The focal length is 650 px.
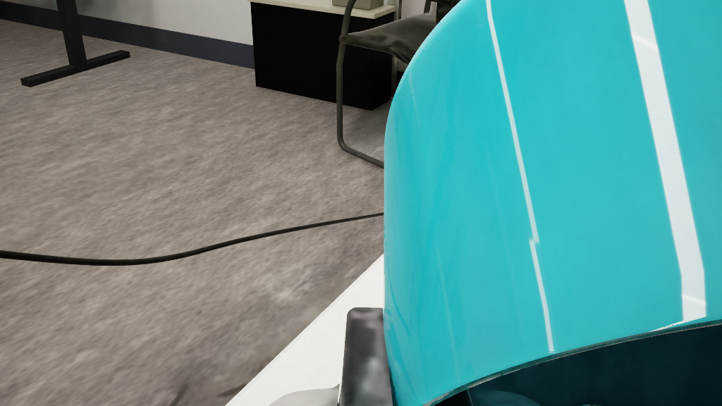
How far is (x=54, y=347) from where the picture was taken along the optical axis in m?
1.56

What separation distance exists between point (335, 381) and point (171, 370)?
1360mm

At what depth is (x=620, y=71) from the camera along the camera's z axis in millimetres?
86

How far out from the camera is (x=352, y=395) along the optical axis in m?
0.10

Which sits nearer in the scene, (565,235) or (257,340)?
(565,235)

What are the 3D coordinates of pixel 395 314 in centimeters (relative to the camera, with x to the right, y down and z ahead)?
(0.6, 1.8, 10.5)

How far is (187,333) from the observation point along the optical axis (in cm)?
160.7

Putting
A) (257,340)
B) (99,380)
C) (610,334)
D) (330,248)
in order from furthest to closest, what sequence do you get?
(330,248) > (257,340) > (99,380) > (610,334)

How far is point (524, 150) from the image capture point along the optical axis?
3.49 inches

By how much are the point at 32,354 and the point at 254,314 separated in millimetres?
527

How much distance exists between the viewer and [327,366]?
24.9cm

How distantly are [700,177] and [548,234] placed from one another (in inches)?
0.71

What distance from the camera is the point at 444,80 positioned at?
11.1 cm

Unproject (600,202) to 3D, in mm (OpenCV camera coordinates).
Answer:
(29, 0, 77)

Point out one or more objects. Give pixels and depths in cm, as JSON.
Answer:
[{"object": "black chair", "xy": [445, 3], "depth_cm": 198.6}]

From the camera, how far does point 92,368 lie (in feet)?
4.90

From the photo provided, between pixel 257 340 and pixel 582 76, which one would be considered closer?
pixel 582 76
